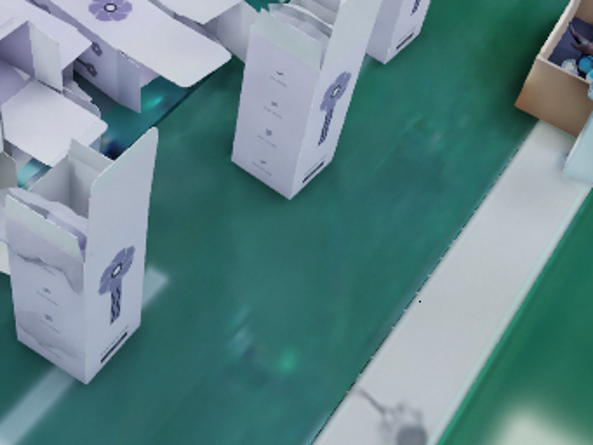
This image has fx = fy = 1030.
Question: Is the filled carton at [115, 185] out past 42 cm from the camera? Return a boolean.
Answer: true

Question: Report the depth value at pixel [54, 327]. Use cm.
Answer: 77.2

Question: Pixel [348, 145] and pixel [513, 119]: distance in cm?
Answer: 18.9

